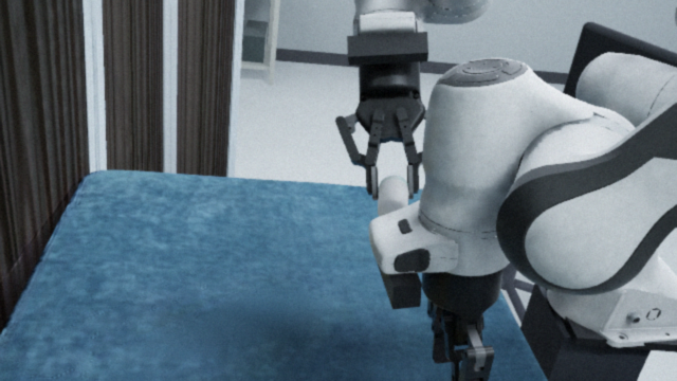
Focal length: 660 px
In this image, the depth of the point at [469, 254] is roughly 22.1 inches.
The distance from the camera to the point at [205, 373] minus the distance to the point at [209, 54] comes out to -45.6 inches.
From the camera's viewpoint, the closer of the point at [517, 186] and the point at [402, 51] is the point at [517, 186].
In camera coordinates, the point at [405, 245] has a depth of 22.4 inches.
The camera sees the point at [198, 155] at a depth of 80.8 inches.
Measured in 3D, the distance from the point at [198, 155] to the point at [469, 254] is 62.9 inches.
